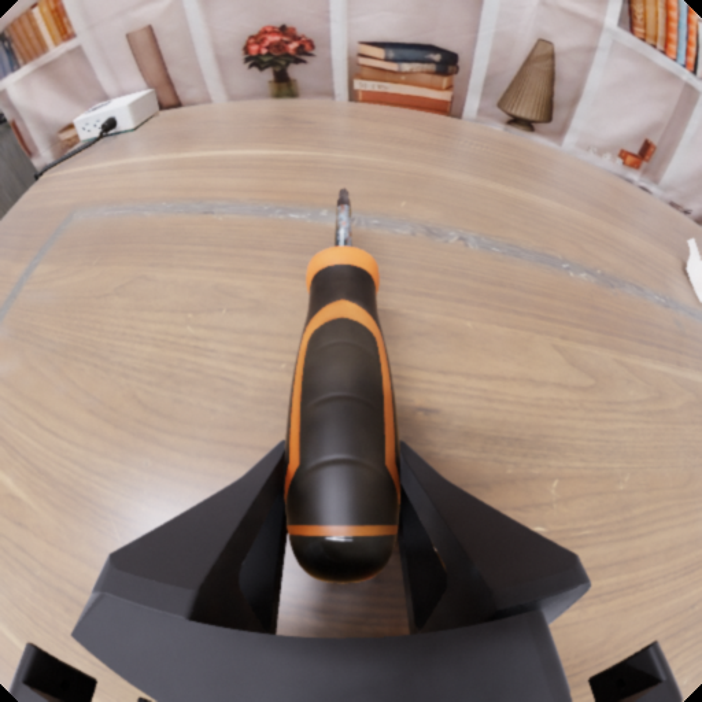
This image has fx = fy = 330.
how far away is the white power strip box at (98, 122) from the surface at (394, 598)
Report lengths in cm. Roughly 64.9 centimetres
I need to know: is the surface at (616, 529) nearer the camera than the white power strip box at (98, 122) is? Yes
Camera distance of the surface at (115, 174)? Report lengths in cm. Roughly 27.7 centimetres
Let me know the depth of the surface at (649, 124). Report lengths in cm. Roughly 25.2 centimetres
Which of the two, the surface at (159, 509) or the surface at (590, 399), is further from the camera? The surface at (590, 399)
